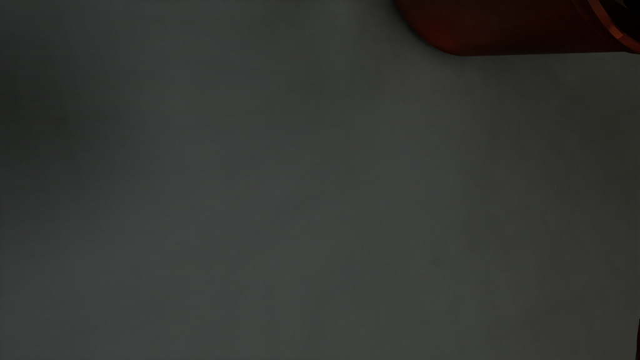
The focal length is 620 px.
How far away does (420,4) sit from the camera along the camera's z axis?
28.5 centimetres

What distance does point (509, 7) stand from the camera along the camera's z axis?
247 millimetres

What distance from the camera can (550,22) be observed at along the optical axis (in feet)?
0.786

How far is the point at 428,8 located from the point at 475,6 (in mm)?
27

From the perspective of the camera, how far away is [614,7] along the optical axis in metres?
0.290

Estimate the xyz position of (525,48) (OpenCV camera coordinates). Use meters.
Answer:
(0.089, -0.057, 0.270)

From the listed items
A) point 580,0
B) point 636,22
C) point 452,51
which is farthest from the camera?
point 452,51

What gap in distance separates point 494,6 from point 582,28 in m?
0.037

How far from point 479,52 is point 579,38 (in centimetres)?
6.2

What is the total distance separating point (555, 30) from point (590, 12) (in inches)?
0.82

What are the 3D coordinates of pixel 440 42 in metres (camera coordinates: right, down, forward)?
(0.058, -0.066, 0.299)

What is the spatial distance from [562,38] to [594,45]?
12 mm

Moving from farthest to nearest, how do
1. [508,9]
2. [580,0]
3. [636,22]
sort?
[636,22] > [508,9] > [580,0]

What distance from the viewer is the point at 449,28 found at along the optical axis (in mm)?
283

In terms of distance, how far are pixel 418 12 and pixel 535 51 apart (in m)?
0.056

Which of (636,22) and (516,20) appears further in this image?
(636,22)

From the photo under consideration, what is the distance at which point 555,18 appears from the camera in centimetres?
23.6

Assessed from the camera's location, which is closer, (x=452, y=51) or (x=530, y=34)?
(x=530, y=34)

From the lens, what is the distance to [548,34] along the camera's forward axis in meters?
0.248

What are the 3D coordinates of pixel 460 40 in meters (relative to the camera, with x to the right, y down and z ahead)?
(0.065, -0.065, 0.288)

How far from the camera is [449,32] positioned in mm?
286

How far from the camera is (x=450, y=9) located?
272 millimetres

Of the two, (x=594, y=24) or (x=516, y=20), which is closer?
(x=594, y=24)
